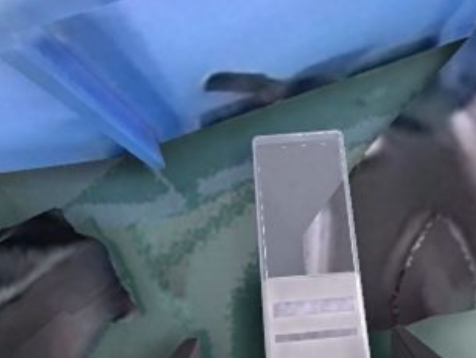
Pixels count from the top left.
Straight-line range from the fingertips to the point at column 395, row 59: 8.0 centimeters.
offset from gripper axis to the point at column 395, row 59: 3.0 centimeters to the right, then 6.1 centimeters up.
